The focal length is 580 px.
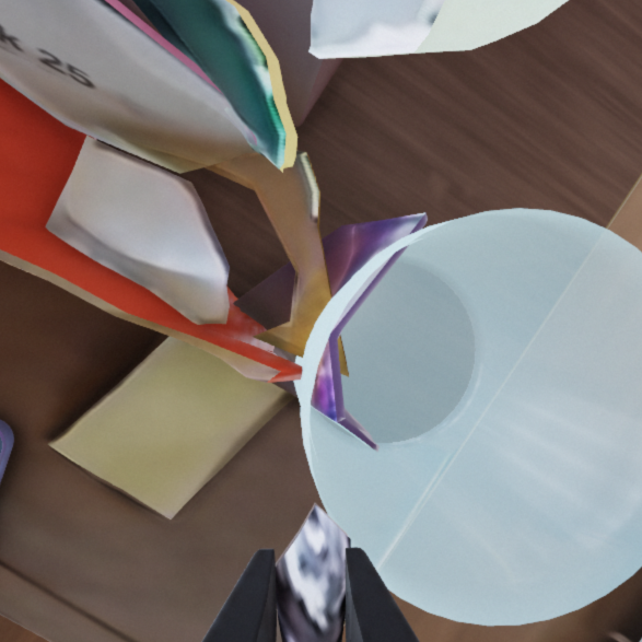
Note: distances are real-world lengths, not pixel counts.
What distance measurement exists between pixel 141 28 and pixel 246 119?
35mm

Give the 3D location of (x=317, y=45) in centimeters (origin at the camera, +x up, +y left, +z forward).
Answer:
(6.3, 0.1, 13.3)

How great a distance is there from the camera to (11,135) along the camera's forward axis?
8.51 inches

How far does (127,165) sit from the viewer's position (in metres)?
0.21

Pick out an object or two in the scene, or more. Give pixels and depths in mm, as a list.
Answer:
- yellow paper slip (195, 407): 288 mm

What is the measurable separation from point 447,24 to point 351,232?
0.09m

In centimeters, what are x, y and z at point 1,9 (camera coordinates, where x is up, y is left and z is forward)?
(9.3, 9.6, 17.3)

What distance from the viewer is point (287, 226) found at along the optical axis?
0.678 feet

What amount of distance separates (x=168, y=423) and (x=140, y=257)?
10.6cm

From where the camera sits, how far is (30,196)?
0.22 metres

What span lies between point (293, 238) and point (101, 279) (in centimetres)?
6.9

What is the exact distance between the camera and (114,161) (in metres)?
0.21

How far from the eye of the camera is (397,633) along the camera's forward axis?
76 millimetres

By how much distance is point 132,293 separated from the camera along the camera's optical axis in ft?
0.68

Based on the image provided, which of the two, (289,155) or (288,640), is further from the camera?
(289,155)

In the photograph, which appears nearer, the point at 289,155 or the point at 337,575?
the point at 337,575

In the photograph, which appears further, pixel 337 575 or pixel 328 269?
pixel 328 269

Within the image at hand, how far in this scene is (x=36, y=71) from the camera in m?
0.19
